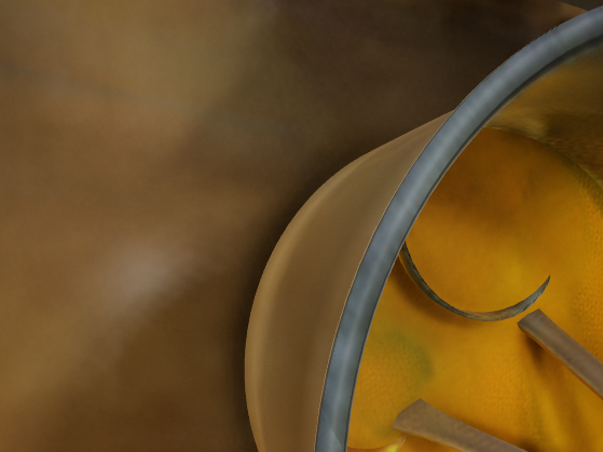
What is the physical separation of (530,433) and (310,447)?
0.131 meters

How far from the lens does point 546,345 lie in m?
0.236

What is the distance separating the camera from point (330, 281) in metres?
0.154

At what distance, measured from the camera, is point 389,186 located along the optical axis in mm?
152

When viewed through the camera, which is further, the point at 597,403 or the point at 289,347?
the point at 597,403

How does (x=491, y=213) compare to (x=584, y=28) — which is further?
(x=491, y=213)

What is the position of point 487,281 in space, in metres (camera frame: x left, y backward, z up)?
(-0.063, -0.238, -0.019)

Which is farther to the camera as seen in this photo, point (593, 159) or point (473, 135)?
point (593, 159)

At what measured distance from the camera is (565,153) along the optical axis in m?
0.248

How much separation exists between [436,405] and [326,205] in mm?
83

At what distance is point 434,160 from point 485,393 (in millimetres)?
137

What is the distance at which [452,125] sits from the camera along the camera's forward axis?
0.127 m

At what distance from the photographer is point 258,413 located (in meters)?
0.201

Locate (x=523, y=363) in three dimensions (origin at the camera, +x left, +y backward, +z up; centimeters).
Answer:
(-7.7, -24.4, -4.7)

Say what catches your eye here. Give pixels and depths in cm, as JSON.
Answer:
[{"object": "steel ladle", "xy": [451, 436], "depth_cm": 22.0}]

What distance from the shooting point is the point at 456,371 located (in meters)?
0.234

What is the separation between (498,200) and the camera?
9.44 inches

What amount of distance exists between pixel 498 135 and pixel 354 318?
0.461 ft
